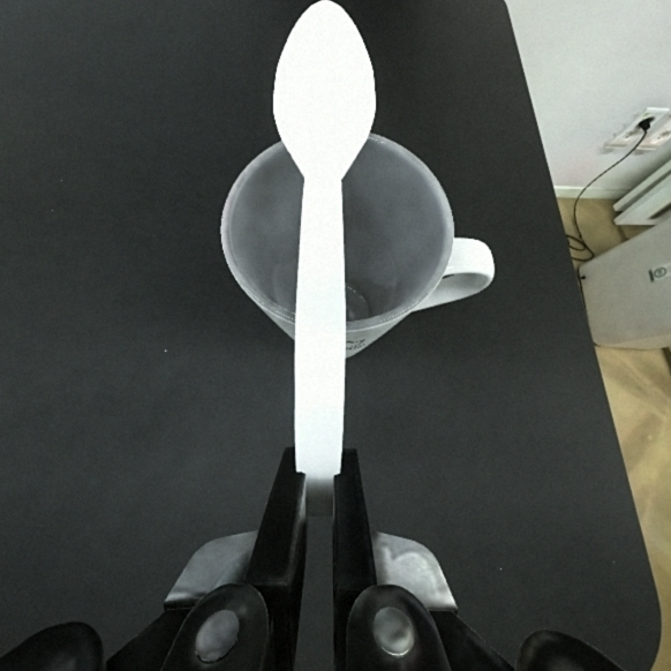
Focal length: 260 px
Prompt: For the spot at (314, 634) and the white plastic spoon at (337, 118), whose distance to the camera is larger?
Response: spot at (314, 634)

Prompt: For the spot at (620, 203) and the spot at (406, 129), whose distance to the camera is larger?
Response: spot at (620, 203)

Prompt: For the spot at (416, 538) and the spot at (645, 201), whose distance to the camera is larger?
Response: spot at (645, 201)

